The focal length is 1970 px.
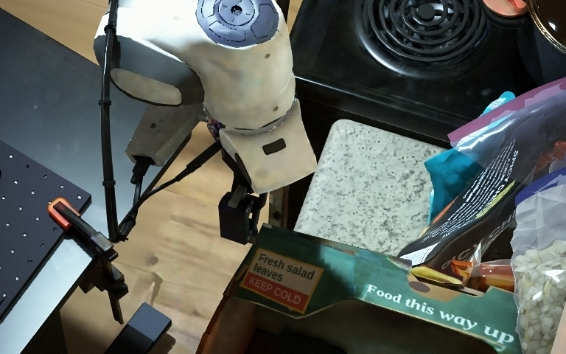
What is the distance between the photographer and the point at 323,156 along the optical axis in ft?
7.97

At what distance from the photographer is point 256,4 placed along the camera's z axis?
1.71 meters

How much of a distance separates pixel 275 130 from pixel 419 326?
1.458 ft

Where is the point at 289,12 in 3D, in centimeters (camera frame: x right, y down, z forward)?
(1.1, -29.5, 352.0)

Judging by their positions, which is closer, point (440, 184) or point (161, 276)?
point (440, 184)

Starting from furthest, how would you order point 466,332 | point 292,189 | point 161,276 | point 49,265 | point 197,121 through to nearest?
point 161,276 > point 292,189 > point 49,265 > point 466,332 > point 197,121

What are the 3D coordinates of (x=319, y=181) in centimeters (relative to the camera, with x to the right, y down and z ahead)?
(4.5, 0.5, 240.9)

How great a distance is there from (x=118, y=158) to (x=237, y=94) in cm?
69.9

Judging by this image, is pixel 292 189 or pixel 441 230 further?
pixel 292 189

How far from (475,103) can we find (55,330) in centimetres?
62.0

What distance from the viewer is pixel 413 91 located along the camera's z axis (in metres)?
2.42

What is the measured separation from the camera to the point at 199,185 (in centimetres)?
336.6

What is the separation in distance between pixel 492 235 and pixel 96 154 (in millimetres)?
530

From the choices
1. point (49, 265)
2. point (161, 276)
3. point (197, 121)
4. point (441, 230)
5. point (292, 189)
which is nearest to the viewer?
point (197, 121)

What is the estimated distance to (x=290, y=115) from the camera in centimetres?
181.5

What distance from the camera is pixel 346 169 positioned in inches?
95.08

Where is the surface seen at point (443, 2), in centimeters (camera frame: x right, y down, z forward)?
(20.0, -21.8, 246.0)

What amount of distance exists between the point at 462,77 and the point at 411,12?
0.345 ft

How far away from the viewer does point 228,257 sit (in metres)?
3.31

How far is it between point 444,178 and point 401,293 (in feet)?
0.95

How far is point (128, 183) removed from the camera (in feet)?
7.91

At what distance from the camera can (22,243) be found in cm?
235.8
